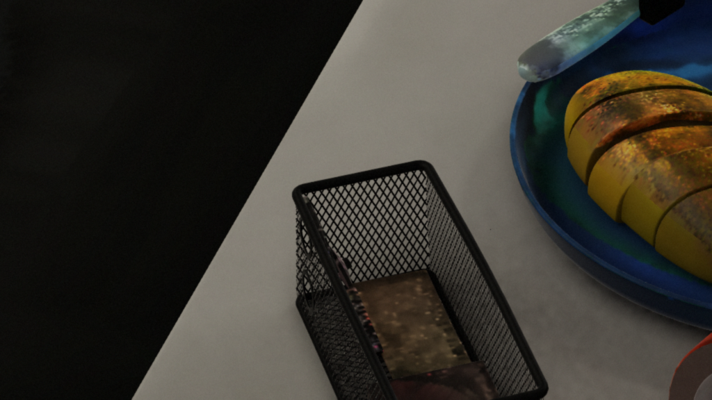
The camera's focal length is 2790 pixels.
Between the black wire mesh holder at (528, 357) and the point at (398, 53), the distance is 29.7cm.
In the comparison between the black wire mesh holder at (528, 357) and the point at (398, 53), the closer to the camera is the black wire mesh holder at (528, 357).
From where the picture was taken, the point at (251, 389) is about 113.1cm away.
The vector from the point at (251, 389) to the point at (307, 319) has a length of 4.5cm.
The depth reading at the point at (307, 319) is 115.9cm.
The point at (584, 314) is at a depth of 116.3cm.
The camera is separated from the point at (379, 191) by 123.2cm.
